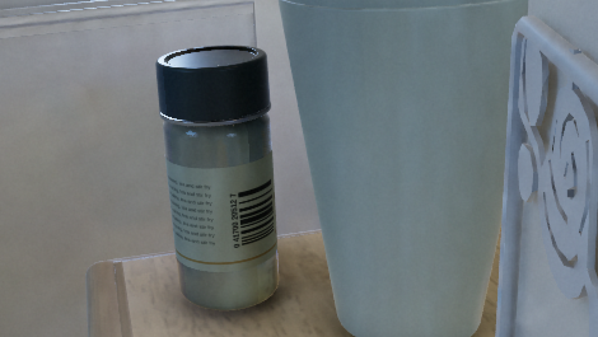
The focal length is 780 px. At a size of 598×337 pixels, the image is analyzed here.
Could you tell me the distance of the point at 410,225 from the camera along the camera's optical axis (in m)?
0.27

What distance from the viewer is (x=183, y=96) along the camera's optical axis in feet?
0.95

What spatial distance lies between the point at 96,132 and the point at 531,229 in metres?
1.24

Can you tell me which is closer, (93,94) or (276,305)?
(276,305)

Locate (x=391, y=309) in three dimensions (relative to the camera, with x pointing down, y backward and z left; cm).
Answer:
(5.1, -28.4, -3.3)

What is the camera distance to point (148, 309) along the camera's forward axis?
0.33 meters

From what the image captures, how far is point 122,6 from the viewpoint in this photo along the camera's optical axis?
127.6 centimetres

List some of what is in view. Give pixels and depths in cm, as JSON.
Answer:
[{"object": "jar", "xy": [195, 101], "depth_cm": 28.8}]

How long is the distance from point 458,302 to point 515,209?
3.95 inches

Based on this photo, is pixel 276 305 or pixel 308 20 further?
pixel 276 305

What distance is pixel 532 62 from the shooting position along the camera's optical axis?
0.551 feet

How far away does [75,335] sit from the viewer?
1462mm

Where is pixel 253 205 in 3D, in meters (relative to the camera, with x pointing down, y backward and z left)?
(0.015, -0.309, 0.018)

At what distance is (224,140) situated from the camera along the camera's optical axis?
294 mm

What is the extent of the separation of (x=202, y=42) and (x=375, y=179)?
1128 mm

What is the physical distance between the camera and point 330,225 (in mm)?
286

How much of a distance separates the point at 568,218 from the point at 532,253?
0.04 meters

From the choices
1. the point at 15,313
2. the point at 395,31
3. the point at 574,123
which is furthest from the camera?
the point at 15,313
